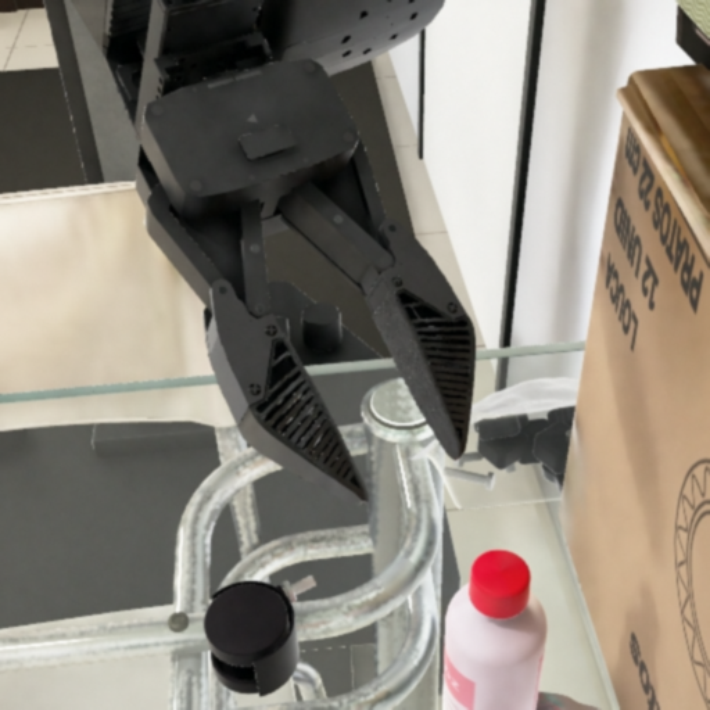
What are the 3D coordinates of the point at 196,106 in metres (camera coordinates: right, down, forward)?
(-0.061, -0.096, 0.393)

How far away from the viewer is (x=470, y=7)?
1.672 metres

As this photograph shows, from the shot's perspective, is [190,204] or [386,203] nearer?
[190,204]

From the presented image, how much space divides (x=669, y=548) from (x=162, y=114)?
249 mm

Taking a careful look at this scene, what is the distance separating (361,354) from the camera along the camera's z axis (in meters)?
1.383

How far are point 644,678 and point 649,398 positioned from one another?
0.125 m

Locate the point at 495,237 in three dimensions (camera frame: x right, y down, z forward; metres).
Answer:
(0.230, -0.192, 1.660)

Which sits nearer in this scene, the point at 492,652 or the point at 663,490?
the point at 663,490

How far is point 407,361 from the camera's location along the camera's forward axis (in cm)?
40.8

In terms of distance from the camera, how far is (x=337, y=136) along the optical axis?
0.404m

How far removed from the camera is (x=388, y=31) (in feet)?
1.560

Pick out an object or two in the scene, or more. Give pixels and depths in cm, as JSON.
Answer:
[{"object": "black caster wheel", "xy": [243, 615], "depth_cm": 46.6}]

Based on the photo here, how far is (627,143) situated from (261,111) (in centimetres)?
14.2

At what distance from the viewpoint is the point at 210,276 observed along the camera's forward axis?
388 mm

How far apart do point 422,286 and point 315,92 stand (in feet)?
0.294

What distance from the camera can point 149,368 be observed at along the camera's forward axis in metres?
0.742

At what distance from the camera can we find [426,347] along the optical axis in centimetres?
39.6

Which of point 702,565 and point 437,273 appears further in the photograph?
point 437,273
